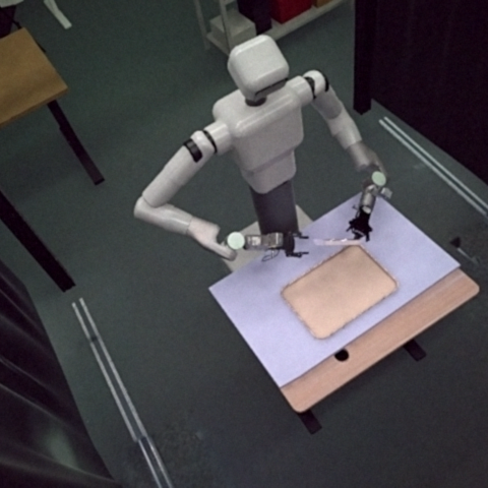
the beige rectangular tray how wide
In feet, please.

In reality, the beige rectangular tray is 0.8 ft wide.

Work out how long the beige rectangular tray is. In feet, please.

End to end, the beige rectangular tray spans about 1.2 ft.

